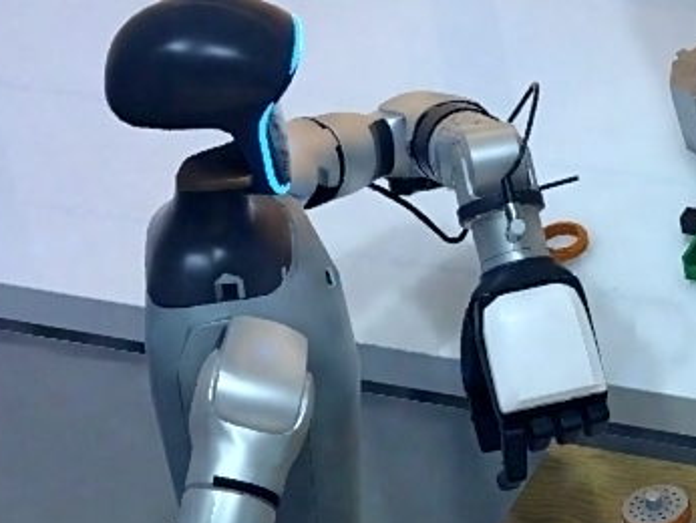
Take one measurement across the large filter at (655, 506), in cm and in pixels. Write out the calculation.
Physical size ~ 5.1 cm
Edge pixels: (621, 506), (687, 506)
Apparent size = 687 - 621 = 66 px
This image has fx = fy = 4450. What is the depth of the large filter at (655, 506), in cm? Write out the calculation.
Distance from the camera = focal length * physical size / apparent size = 4450 * 5.1 / 66 = 343.9 cm
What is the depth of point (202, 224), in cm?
314.4
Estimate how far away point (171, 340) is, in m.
3.130
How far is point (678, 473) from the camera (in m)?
3.452
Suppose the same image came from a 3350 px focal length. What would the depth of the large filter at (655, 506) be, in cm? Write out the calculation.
Distance from the camera = focal length * physical size / apparent size = 3350 * 5.1 / 66 = 258.9 cm
